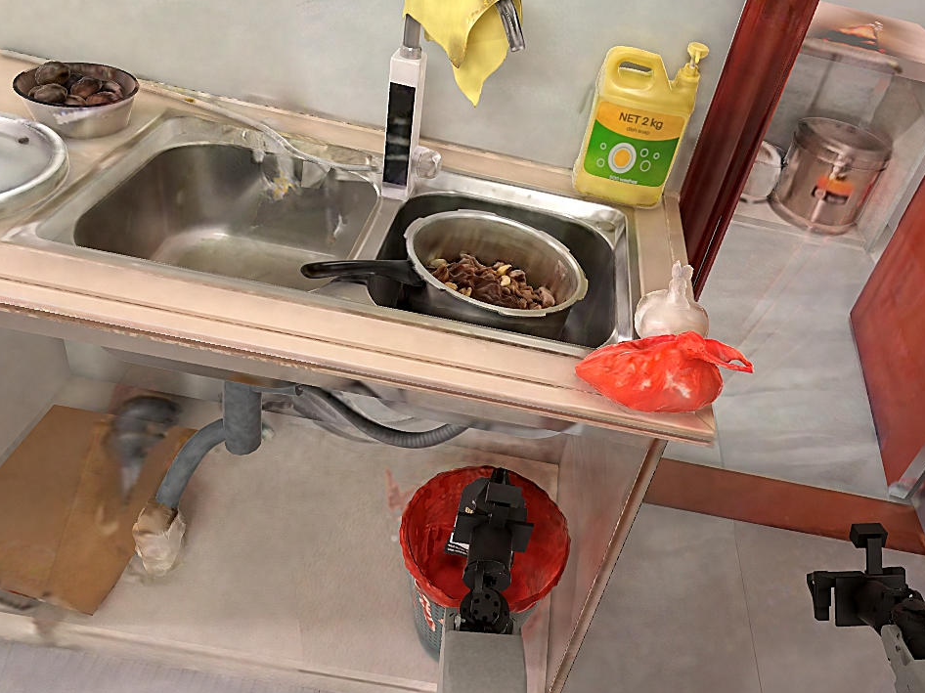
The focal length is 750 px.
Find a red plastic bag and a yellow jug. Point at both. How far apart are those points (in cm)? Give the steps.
Red plastic bag: pixel (633, 370), depth ≈ 79.2 cm
Yellow jug: pixel (631, 173), depth ≈ 117.0 cm
Offset across the image ≈ 25.5 cm
Depth offset = 117.0 - 79.2 = 37.8 cm
Distance = sqrt(offset across the image^2 + depth offset^2) = sqrt(25.5^2 + 37.8^2) = 45.6 cm
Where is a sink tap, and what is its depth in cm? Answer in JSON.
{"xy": [403, 119], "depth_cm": 105.4}
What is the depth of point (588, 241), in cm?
119.7
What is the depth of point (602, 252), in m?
1.171
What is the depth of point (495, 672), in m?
0.808
